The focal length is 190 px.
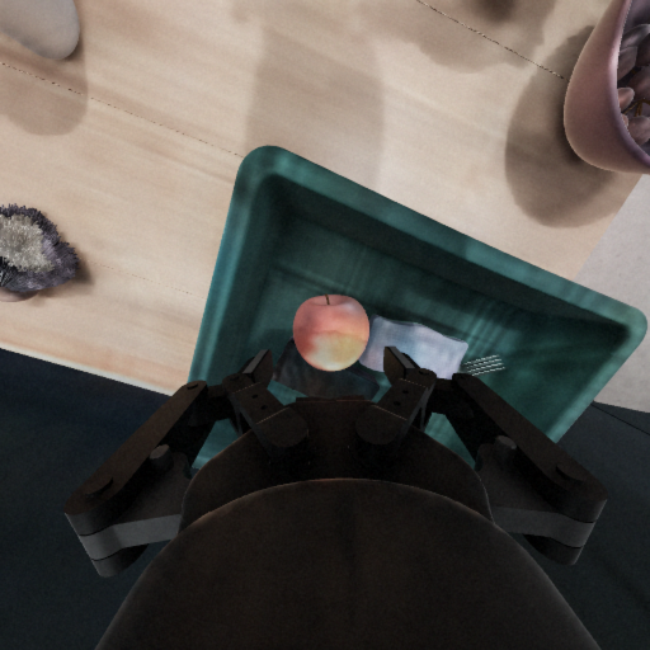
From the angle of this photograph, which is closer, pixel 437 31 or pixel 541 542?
pixel 541 542

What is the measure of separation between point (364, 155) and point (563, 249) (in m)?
0.24

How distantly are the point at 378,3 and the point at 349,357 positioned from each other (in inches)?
11.72

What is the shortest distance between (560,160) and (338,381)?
31.6 cm

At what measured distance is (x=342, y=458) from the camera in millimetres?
59

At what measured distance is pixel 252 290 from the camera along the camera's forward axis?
0.18 meters

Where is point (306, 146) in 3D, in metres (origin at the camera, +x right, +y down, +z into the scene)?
(-0.018, -0.172, 0.187)

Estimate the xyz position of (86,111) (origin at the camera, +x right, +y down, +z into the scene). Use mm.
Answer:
(-219, -197, 179)

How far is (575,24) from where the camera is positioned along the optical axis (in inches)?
6.56

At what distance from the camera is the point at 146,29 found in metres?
0.17

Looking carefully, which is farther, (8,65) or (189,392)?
(8,65)

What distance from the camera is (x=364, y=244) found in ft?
0.66

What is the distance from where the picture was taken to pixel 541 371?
0.660ft

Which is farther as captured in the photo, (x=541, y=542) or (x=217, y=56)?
(x=217, y=56)

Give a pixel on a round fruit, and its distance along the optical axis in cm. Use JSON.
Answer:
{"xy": [337, 318], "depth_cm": 15.9}

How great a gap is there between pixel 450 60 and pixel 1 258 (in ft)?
1.42

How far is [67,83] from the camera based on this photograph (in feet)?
0.57

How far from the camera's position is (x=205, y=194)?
19.7 cm
